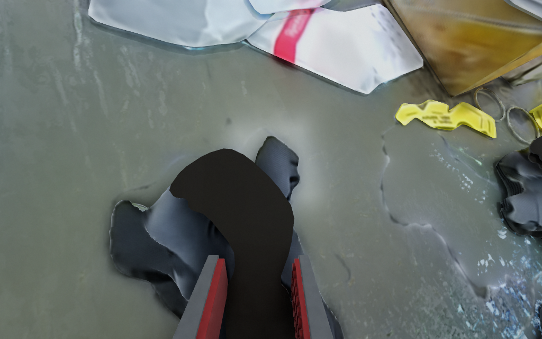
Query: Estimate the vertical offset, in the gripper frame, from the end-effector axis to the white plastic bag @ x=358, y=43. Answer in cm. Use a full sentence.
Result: The TCP, moving up or down in the gripper's own frame to center on the white plastic bag @ x=358, y=43, needs to go 11.7 cm up.
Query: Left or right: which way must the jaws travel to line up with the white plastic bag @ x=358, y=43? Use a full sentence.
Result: The white plastic bag @ x=358, y=43 is positioned to the gripper's right.
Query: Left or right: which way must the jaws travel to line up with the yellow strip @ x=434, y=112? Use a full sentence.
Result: The yellow strip @ x=434, y=112 is positioned to the gripper's right.
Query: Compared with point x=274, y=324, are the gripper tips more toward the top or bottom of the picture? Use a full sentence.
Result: The gripper tips are nearer the top of the picture than point x=274, y=324.
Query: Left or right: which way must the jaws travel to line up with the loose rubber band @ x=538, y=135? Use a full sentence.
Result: The loose rubber band @ x=538, y=135 is positioned to the gripper's right.
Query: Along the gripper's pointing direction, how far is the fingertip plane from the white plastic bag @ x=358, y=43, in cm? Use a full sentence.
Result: Along where the gripper points, the separation between its tips and the white plastic bag @ x=358, y=43 is 24.0 cm.
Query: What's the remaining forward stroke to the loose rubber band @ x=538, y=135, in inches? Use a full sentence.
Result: The gripper's remaining advance to be level with the loose rubber band @ x=538, y=135 is 8.2 in.
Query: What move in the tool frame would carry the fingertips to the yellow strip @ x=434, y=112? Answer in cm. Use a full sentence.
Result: Using the gripper's own axes, the move from the fingertips to the yellow strip @ x=434, y=112 is 21.1 cm right, 4.0 cm up and 19.6 cm forward.
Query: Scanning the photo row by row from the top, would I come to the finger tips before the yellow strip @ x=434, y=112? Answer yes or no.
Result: No.
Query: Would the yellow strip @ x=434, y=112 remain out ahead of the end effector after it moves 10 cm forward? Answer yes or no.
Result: Yes.
